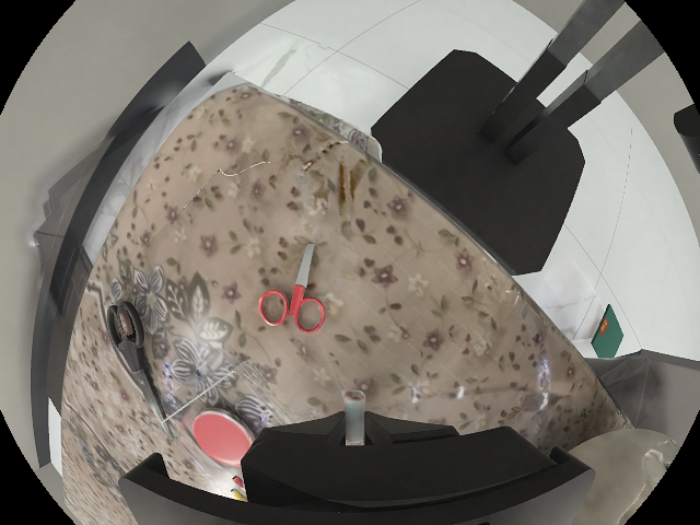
**I'd like the distance from the camera to the spot at pixel 218,183.**
Its depth is about 147 millimeters.

**How far off is the spot at pixel 218,183 from the spot at pixel 360,298?**
About 114 millimeters, straight-line.

**Depth of the red round container at 213,424 from the viewer?**
The red round container at 213,424 sits about 130 millimeters away.

**Depth estimate for the small red handled scissors at 301,276, please.**
I'd estimate 139 millimeters.

**The black handled scissors at 137,364 is how far from the camera?**
132 millimeters, roughly.

**What distance separates the spot at pixel 186,229 from the camera?**
145 millimeters, roughly.

**Who is nearer to the camera, the spot at pixel 360,298 or the spot at pixel 346,133?**
It's the spot at pixel 360,298.

**From the camera, how far is the spot at pixel 81,339?**
Maybe 142 millimeters.

